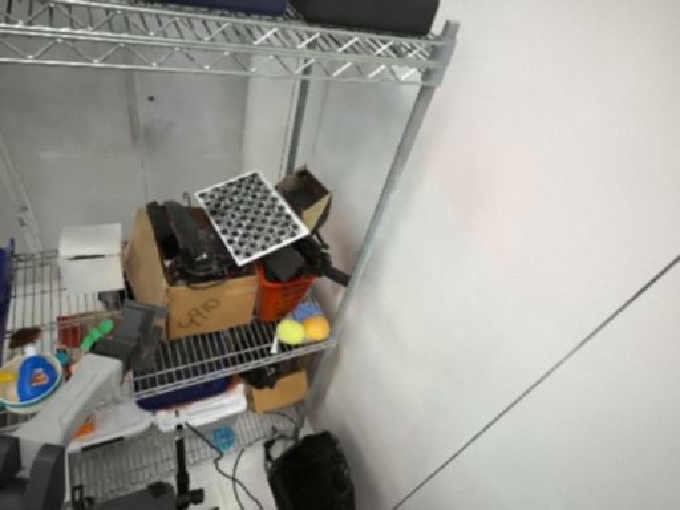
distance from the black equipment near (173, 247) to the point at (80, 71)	89.5 cm
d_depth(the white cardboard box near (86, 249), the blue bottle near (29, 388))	17.7 cm
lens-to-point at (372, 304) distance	117.7 cm
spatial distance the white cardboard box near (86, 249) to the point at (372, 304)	76.9 cm
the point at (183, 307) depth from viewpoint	104.2 cm
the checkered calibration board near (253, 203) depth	111.9 cm
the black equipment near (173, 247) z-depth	102.4 cm
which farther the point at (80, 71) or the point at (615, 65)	the point at (80, 71)
